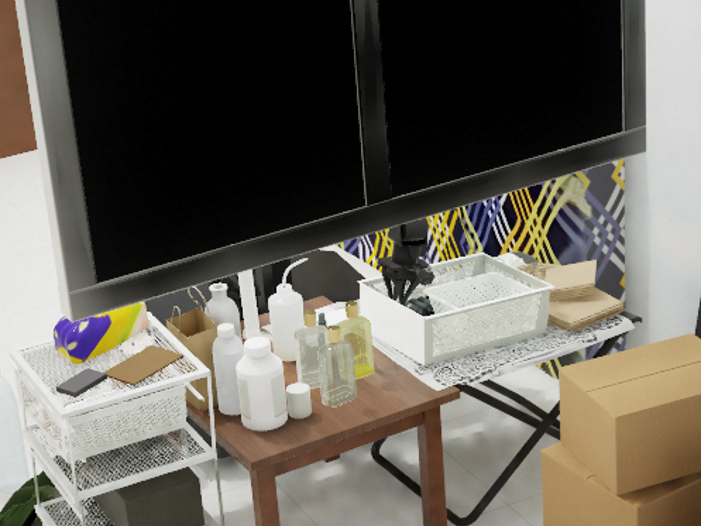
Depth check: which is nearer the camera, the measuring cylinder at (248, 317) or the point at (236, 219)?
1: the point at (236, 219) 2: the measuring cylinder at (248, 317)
1
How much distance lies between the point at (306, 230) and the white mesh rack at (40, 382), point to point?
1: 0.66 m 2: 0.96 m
2
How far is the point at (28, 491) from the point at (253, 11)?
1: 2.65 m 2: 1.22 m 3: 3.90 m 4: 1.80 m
4
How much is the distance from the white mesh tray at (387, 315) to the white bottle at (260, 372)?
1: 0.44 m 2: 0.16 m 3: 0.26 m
1
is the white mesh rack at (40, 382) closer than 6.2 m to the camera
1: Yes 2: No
1
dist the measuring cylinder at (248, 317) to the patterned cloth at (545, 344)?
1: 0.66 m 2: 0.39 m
1
